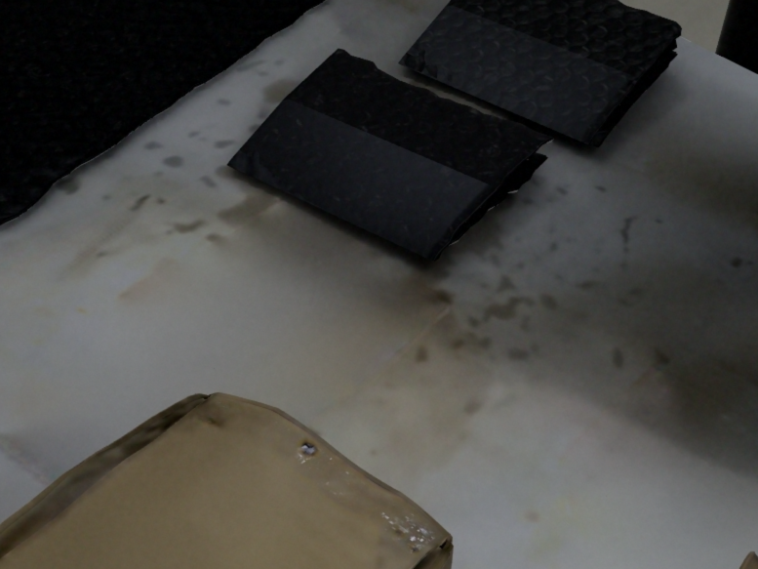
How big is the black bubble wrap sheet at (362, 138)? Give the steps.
Actual size ≈ 13.4 cm
Opposite edges: (282, 101), (500, 202)
Size in pixels = √((500 - 282)² + (202 - 101)²) = 240 px
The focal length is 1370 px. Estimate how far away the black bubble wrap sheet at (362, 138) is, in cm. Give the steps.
Depth = focal length · actual size / size in pixels = 1370 · 13.4 / 240 = 76.5 cm
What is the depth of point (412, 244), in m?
0.692
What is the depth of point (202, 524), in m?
0.446
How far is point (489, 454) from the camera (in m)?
0.614
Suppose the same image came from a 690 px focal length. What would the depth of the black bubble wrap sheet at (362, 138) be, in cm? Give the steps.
Depth = focal length · actual size / size in pixels = 690 · 13.4 / 240 = 38.5 cm
